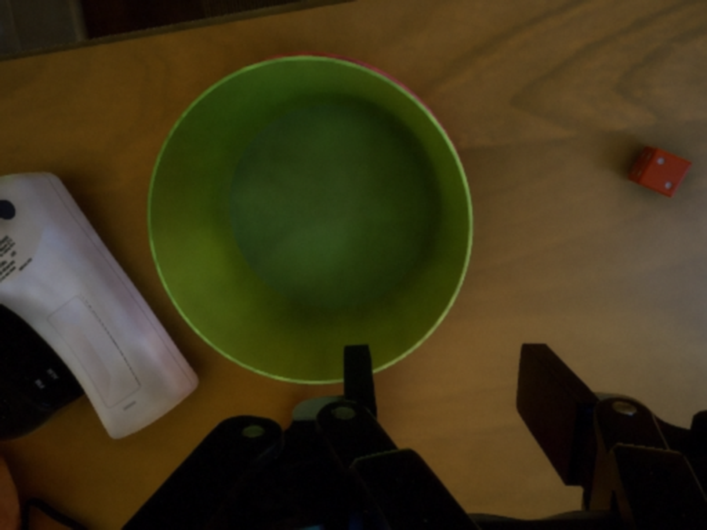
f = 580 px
How far forward until the jaws are level with the black power cord? [millimetres] Answer: Projected onto the approach axis, the distance from the fingertips to the black power cord comes to 147 mm.
how much further forward from the gripper tips to the green bowl near (352, 198)
[millimetres] Answer: The forward distance from the fingertips along the gripper's pointing direction to the green bowl near (352, 198) is 93 mm.
Looking at this photo, what's the depth of the red die? [millimetres] Answer: Along the camera's viewing axis, the red die is 225 mm out.
For a student exercise: find the displacement, in the gripper frame, from the fingertips to the spot at (343, 97). [millimetres] Answer: Expressed in the hand's own frame, the displacement to the spot at (343, 97) is 26 mm left, 80 mm up and 92 mm forward.
